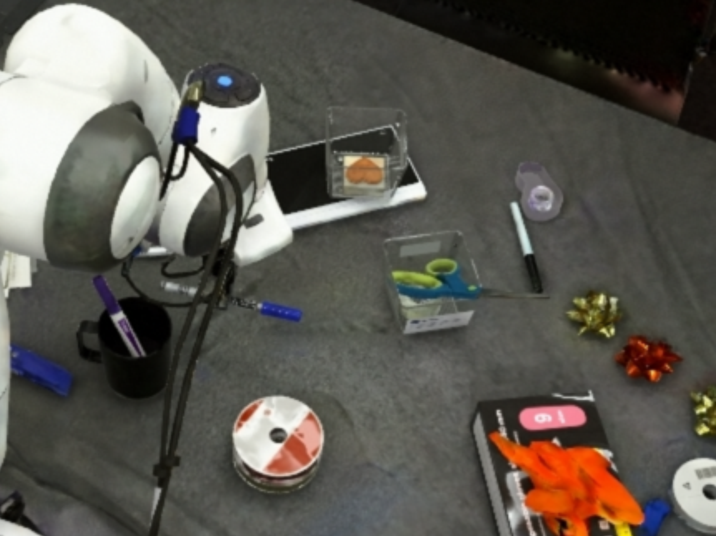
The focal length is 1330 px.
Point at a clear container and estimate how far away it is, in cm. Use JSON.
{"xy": [424, 249], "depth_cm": 159.5}
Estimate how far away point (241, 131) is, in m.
1.214
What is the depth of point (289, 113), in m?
1.796
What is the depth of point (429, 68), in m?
1.843
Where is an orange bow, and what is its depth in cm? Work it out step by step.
Position in the image: (658, 362)
Edge pixels: (628, 338), (663, 373)
Span in the image = √((663 − 628)² + (373 − 338)²) = 49 px
Actual span ≈ 5.7 cm
Depth = focal length × actual span / span in the image = 1330 × 5.7 / 49 = 154.7 cm
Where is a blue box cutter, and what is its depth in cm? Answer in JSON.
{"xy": [47, 379], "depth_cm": 153.7}
